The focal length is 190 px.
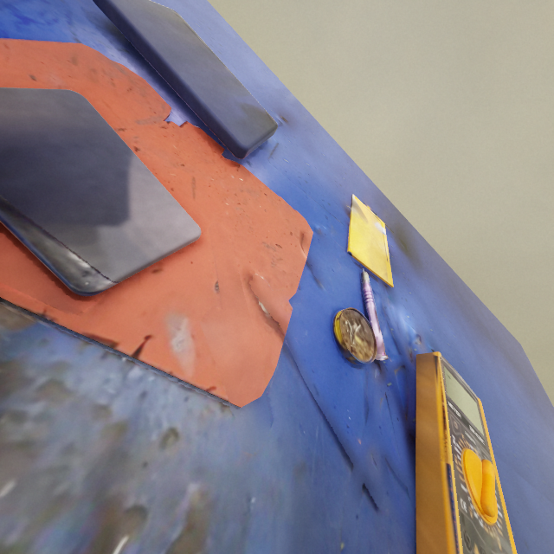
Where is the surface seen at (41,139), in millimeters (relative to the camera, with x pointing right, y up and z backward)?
(-125, 73, -104)

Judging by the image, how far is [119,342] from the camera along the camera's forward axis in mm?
92

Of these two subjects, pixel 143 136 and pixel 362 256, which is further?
pixel 362 256

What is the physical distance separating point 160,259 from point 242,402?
0.096 meters

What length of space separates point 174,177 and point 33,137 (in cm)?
6.9

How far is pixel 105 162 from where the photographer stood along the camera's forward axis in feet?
0.387

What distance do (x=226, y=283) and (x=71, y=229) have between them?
3.21 inches

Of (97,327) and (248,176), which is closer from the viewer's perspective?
(97,327)

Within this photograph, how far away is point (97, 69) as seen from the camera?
15.4cm

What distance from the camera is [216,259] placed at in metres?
0.141

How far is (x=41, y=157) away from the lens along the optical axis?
100 millimetres

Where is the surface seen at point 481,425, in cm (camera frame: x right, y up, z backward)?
(22.1, -16.0, -21.0)

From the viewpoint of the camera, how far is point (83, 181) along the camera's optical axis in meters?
0.106

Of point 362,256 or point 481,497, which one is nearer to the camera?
point 481,497

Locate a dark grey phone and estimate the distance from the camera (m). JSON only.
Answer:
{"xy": [61, 168], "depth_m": 0.103}

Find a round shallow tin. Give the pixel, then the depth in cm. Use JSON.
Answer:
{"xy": [348, 341], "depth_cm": 17.5}

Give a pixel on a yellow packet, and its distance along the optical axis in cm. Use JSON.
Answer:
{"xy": [363, 240], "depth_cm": 30.0}

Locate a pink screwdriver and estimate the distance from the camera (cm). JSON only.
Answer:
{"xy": [370, 295], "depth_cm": 22.8}

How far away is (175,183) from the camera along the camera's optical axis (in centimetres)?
14.9

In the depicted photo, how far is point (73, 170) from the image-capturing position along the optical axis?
10.6cm

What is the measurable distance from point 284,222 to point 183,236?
110mm
